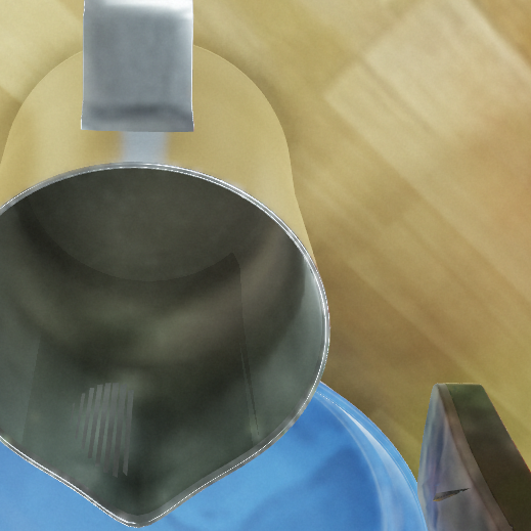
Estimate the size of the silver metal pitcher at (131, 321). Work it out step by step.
Physical span ≈ 9.5 cm
Edge pixels: (56, 479), (249, 79)
Span in the image = sqrt((249 - 56)^2 + (479 - 79)^2) = 444 px
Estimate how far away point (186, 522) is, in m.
0.28
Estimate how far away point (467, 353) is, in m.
0.25
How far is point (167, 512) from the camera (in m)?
0.17
